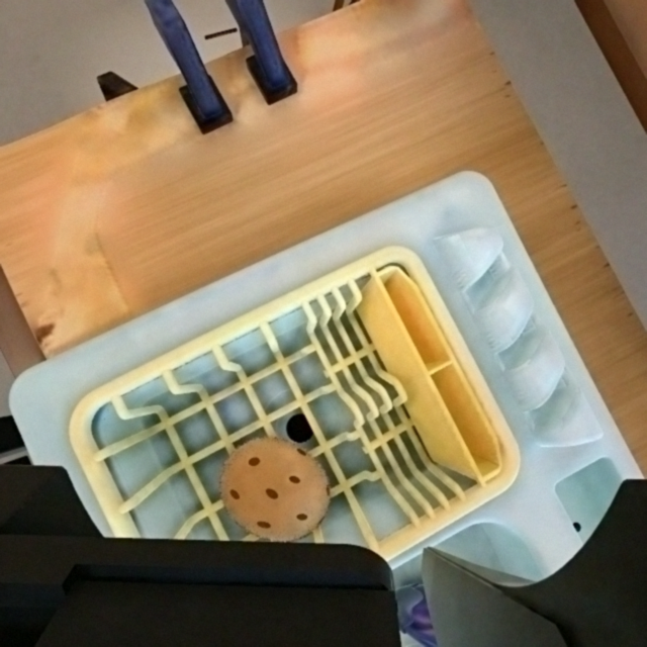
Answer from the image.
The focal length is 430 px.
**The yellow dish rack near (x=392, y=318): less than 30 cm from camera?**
Yes

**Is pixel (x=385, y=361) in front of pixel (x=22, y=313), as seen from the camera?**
Yes

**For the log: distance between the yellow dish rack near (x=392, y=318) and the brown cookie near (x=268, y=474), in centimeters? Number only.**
10.0

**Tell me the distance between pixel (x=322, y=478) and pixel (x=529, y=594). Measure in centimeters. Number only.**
16.0

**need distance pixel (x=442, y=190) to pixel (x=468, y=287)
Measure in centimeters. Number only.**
5.3

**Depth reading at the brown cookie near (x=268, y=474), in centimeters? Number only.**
21.4

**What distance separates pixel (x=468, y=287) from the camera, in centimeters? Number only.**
21.1

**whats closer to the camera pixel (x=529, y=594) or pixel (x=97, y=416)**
pixel (x=529, y=594)

